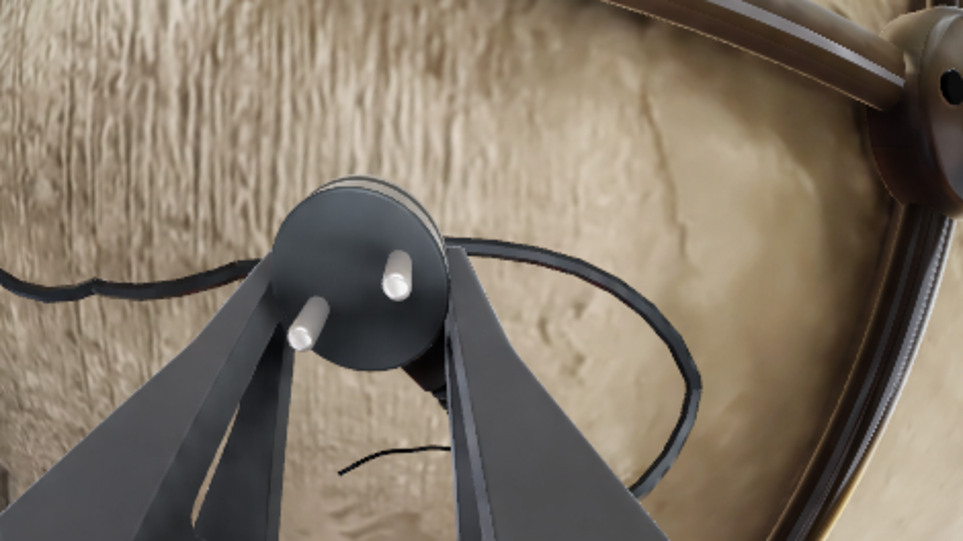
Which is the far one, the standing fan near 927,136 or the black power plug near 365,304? The standing fan.
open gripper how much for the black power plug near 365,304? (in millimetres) 31 millimetres.
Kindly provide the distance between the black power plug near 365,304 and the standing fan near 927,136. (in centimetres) 24.1 centimetres.
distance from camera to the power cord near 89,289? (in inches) 6.2 inches.
